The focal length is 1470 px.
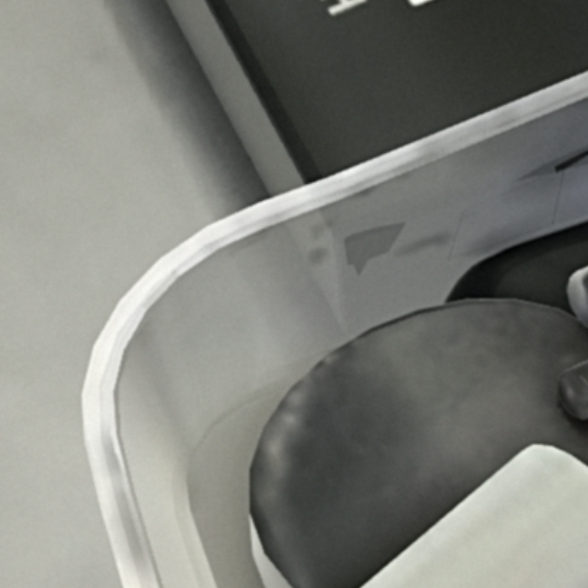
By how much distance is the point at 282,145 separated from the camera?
194 mm

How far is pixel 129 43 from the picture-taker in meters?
0.241

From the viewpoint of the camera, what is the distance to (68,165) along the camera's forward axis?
232mm

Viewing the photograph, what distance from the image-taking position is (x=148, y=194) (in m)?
0.229

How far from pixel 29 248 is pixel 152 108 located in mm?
30

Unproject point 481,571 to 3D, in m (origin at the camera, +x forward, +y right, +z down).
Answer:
(0.146, 0.019, 0.028)

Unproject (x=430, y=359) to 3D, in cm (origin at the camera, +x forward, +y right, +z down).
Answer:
(18.7, 1.7, 0.8)

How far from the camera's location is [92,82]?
238 millimetres

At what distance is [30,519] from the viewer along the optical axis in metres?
0.207

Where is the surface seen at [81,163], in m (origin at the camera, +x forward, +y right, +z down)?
(0.232, -0.032, -0.020)

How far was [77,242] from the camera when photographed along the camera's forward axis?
226 millimetres

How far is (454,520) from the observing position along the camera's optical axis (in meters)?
0.155

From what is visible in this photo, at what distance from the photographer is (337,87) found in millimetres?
194
